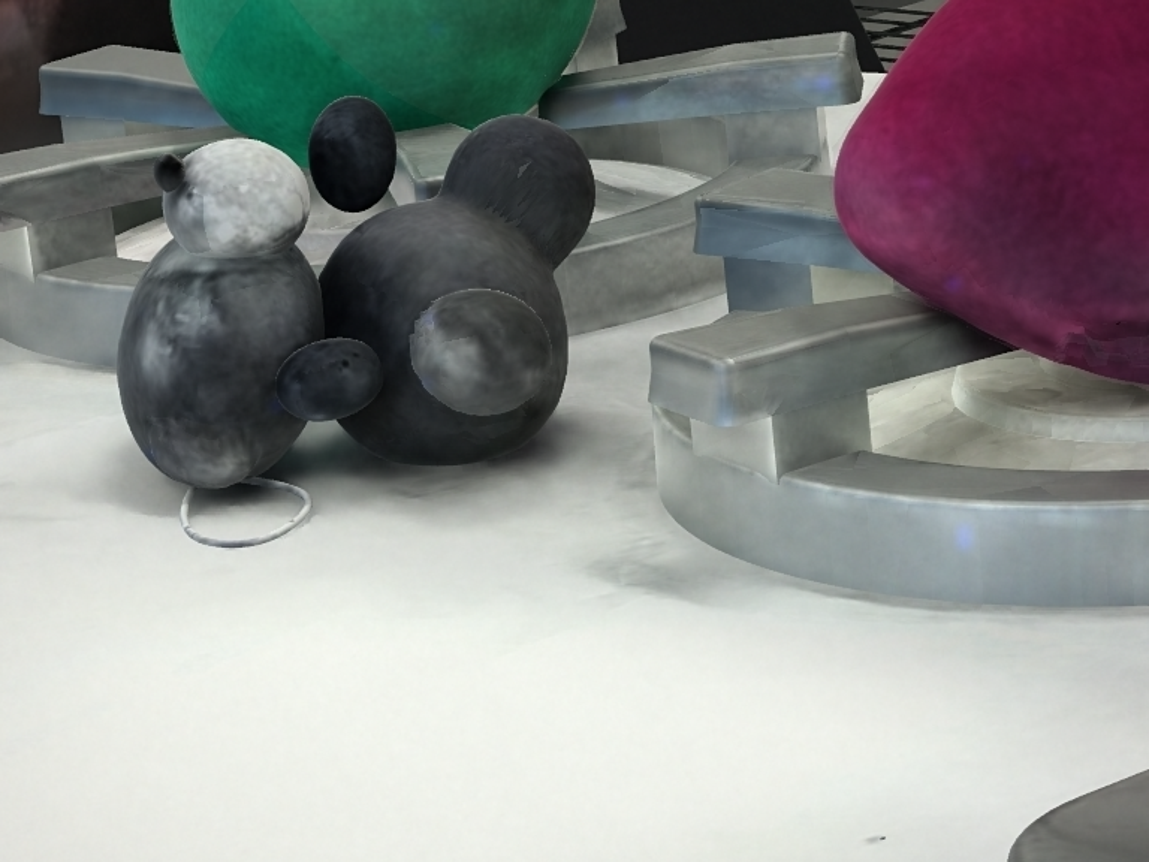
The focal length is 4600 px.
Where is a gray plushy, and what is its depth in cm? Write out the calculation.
Position in the image: (380, 331)
Edge pixels: (116, 354), (564, 314)
Apparent size = √((564 - 116)² + (354 - 314)²) = 450 px
Actual size ≈ 5.7 cm
Depth = focal length × actual size / apparent size = 4600 × 5.7 / 450 = 58.3 cm
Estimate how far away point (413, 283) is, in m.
0.578
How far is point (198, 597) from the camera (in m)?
0.546
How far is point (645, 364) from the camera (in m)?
0.625
